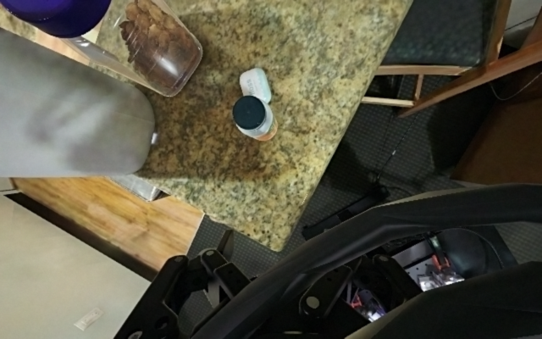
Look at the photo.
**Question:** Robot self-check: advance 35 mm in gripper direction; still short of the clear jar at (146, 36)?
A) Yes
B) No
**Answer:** A)

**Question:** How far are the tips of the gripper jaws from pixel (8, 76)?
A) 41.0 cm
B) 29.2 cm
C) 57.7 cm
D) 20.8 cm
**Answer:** B)

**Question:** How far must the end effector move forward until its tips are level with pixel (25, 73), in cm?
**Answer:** 2.2 cm

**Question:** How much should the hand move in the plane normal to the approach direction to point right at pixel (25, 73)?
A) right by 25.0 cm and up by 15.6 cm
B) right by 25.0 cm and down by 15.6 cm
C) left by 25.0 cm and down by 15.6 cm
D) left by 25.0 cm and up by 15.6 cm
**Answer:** D)

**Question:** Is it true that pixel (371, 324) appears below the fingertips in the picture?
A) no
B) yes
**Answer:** B)

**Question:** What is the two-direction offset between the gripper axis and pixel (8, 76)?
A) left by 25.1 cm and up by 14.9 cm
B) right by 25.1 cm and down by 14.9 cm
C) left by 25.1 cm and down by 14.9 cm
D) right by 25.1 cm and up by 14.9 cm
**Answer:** A)

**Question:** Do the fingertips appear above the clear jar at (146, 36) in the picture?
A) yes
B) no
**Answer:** B)

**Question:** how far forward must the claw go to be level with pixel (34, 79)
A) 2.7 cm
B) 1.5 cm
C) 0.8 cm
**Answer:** A)

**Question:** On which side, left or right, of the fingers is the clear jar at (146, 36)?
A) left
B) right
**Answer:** A)

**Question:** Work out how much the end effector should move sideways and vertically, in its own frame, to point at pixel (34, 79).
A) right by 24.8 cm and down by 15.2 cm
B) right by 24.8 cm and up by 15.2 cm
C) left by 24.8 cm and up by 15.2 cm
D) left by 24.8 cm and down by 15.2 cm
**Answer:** C)

